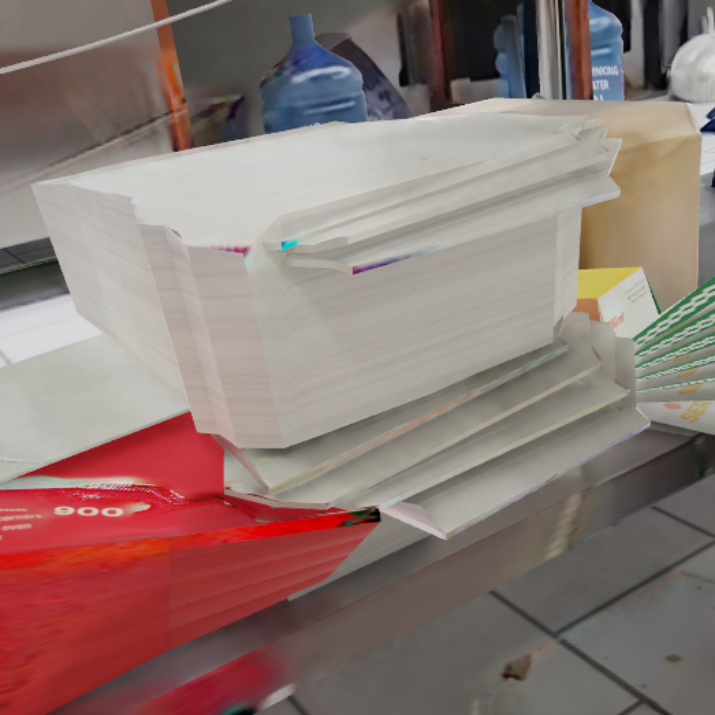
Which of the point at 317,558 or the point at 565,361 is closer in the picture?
the point at 317,558

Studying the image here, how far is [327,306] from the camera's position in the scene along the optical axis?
1.550ft

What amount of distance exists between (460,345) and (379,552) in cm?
15.0

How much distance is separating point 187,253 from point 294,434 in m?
0.112

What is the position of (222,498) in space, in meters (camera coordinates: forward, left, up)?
(0.490, 0.073, -0.076)

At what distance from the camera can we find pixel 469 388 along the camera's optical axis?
532 millimetres

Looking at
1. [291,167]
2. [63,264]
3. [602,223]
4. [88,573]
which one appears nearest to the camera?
[88,573]

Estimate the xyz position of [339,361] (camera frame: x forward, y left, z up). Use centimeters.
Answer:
(48.8, 0.9, -0.2)

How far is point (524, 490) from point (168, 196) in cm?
25.0

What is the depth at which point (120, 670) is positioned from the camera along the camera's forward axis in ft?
1.669

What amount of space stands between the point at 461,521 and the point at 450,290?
0.425 feet

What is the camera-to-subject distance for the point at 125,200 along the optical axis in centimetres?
51.4

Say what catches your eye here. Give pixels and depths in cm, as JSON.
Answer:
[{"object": "red flat cartons", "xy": [108, 614], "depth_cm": 46.9}, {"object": "white flat cartons", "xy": [401, 211], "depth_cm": 45.1}]

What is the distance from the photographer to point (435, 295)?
50.7cm

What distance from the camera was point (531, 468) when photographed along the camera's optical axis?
1.676 ft

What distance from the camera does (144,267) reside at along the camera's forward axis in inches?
20.90

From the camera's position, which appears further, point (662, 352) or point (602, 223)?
point (602, 223)

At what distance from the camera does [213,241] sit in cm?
44.2
